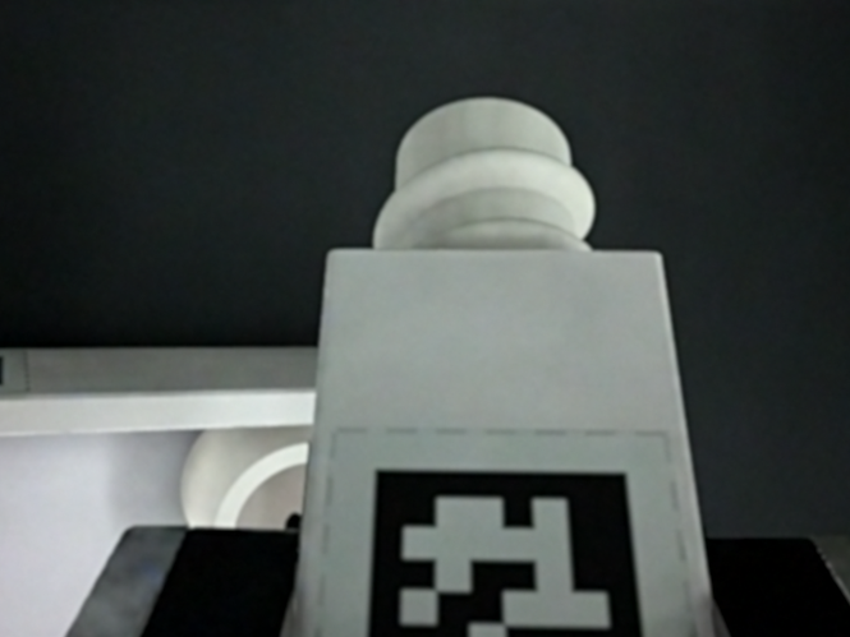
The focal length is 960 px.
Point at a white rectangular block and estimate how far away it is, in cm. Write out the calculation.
Pixel: (537, 377)
Endpoints: (313, 416), (683, 416)
Span in the image = 683 − 313 = 370 px
Real span ≈ 3.0 cm
Depth = focal length × real span ÷ span in the image = 960 × 3.0 ÷ 370 = 7.8 cm
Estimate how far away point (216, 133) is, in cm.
17.2
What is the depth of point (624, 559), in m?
0.07
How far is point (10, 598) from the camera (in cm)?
17.0
